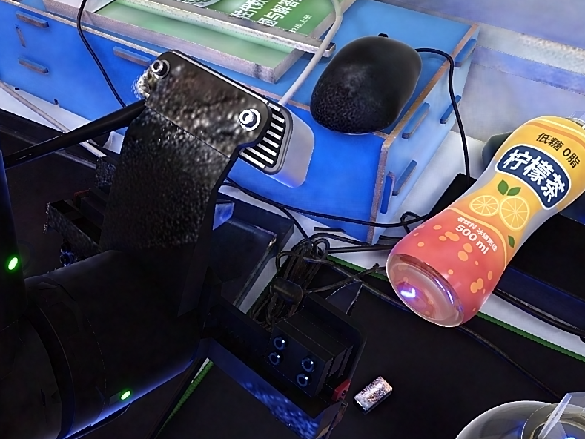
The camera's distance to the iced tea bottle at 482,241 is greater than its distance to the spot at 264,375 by 16.9 centimetres.
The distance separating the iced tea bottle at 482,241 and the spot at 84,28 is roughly 38.8 centimetres.
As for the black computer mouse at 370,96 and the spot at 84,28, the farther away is the spot at 84,28.
